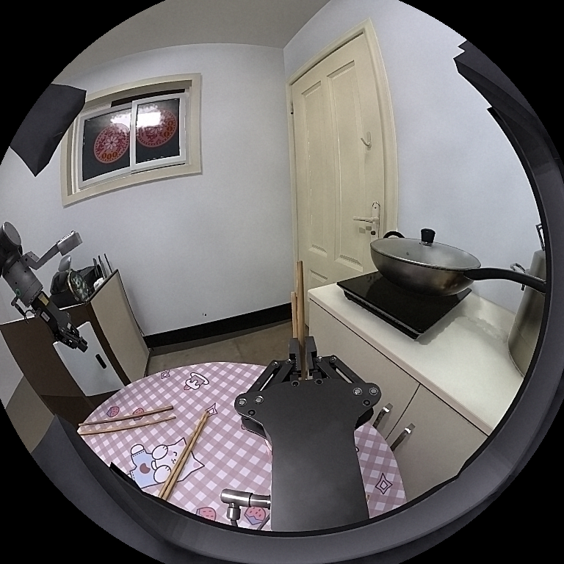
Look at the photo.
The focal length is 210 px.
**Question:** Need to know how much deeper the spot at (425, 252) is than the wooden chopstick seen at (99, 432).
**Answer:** 0.210 metres

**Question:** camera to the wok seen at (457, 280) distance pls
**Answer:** 0.347 metres

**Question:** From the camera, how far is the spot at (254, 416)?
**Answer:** 0.101 metres

